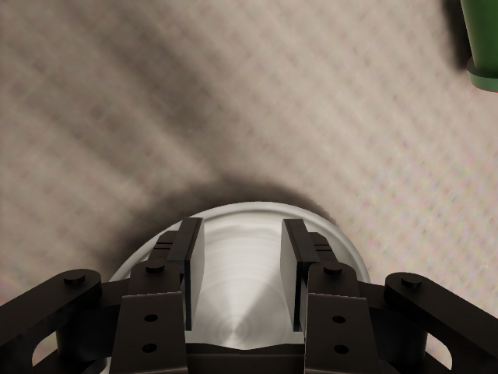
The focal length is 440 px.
Q: Is 1.1in more than the distance from the fingertips to pixel (279, 219)? (yes/no)
A: No
Q: Is 2in more than the distance from the fingertips to pixel (485, 59)? (yes/no)
A: No
Q: Is 2in more than the distance from the fingertips to pixel (201, 298)? (yes/no)
A: No
